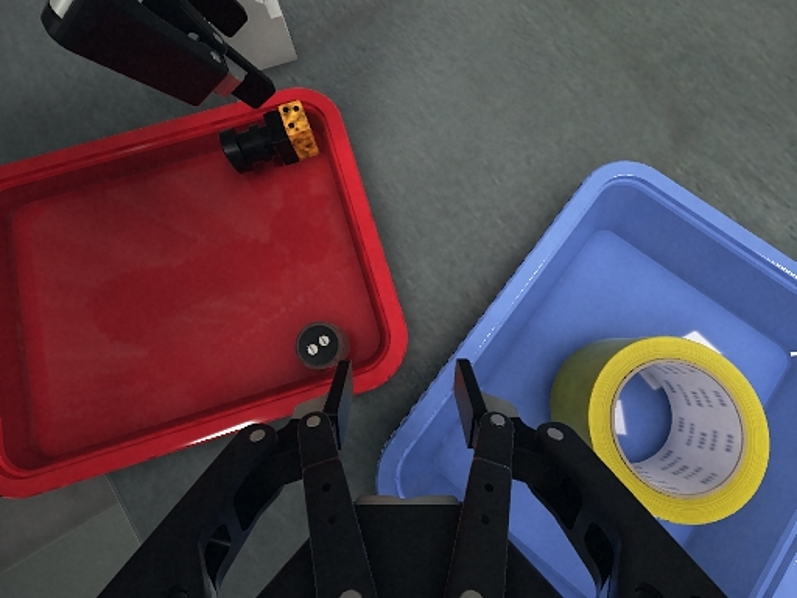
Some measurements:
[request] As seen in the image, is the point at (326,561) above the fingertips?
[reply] Nope.
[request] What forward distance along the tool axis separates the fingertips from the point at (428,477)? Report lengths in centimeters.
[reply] Around 1.9 cm forward.
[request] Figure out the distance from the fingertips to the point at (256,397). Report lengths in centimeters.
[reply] I'd put it at 14.0 cm.
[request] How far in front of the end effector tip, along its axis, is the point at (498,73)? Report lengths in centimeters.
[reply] The point at (498,73): 21.9 cm.
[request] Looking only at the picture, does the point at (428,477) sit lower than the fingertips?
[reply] Yep.
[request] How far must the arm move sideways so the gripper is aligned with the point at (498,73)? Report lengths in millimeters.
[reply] Probably 93 mm to the right.
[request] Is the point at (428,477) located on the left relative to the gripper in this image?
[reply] Nope
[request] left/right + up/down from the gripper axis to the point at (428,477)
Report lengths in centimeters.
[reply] Move 2.0 cm to the right and 11.1 cm down.
